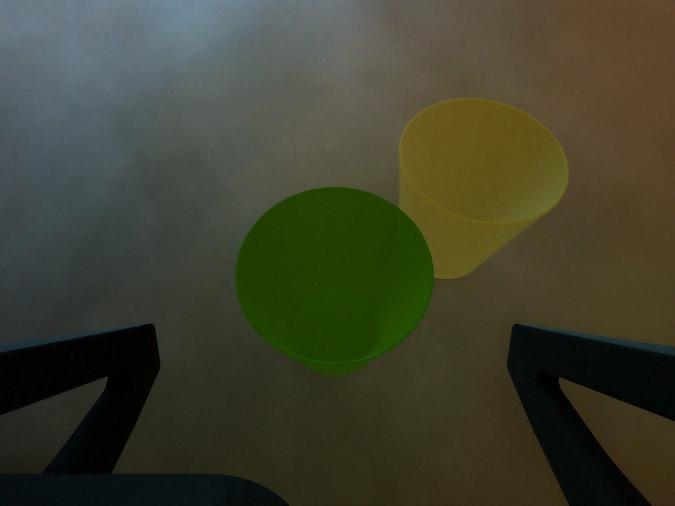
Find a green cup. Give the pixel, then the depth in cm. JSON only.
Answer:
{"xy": [320, 255], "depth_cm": 20.7}

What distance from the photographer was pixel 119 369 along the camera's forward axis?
8.7 centimetres

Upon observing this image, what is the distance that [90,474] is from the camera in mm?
24

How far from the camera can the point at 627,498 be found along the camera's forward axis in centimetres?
7.2

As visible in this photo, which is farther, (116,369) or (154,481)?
(116,369)

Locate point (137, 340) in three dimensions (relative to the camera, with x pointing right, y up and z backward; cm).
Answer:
(-5.1, -2.2, -9.5)

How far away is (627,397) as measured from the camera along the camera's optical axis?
64mm

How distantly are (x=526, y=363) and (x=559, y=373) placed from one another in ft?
0.046

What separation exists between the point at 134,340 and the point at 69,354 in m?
0.022

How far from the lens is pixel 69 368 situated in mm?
72

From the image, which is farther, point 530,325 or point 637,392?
point 530,325

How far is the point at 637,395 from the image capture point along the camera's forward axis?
6.2 cm

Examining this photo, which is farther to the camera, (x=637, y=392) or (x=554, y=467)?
(x=554, y=467)

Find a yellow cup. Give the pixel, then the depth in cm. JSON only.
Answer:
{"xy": [500, 157], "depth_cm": 21.3}

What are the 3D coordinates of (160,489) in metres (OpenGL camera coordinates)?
(-0.011, -0.015, -0.024)

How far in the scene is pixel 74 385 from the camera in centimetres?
7.3

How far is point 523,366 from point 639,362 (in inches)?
1.47

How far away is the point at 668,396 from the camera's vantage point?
0.185ft

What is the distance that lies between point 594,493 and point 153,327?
108mm
